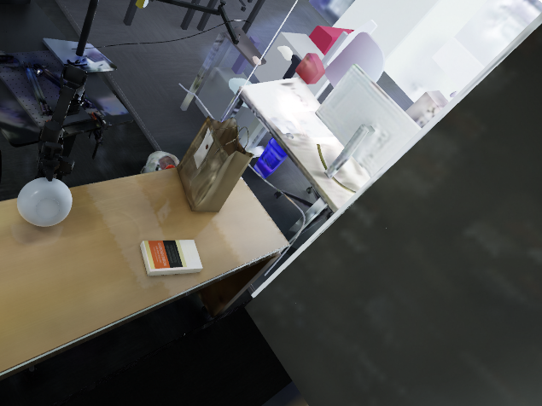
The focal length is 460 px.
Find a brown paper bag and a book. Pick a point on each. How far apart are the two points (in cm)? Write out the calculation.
Brown paper bag: at (205, 158), depth ≈ 188.3 cm
Book: at (169, 260), depth ≈ 168.8 cm
Difference across the image ≈ 41.2 cm
Depth difference = 188.3 − 168.8 = 19.5 cm
Distance = √(difference across the image² + depth difference²) = √(41.2² + 19.5²) = 45.6 cm
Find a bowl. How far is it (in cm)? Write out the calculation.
Location: (47, 201)
Edge pixels: (44, 177), (44, 226)
Span in pixels = 226 − 177 = 49 px
True span ≈ 16.1 cm
Distance = focal length × true span ÷ span in pixels = 460 × 16.1 ÷ 49 = 151.1 cm
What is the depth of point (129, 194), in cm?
182.7
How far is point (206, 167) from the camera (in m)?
1.834
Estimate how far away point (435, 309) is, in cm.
196.0
